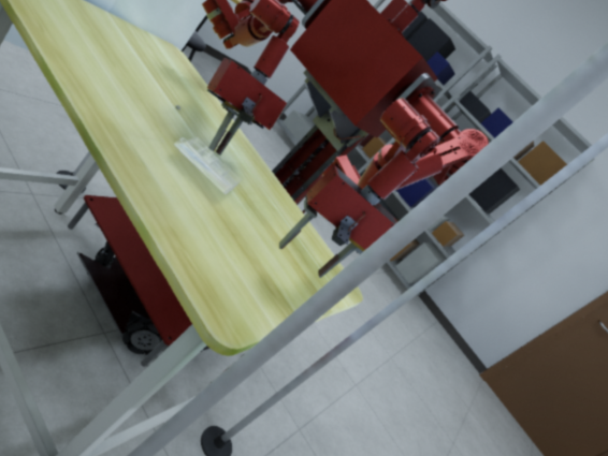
### What's the distance from my viewpoint to the clear plastic compartment box at (197, 150)?
Looks like 1.02 m.

### distance camera the point at (37, 200)
Close to 1.64 m.

### What is the distance between the clear plastic compartment box at (197, 150) and the point at (56, 305), measured point to point?
Straight line: 0.77 m.

### Would you say the point at (11, 203) sits under 3 m away from the camera?
yes

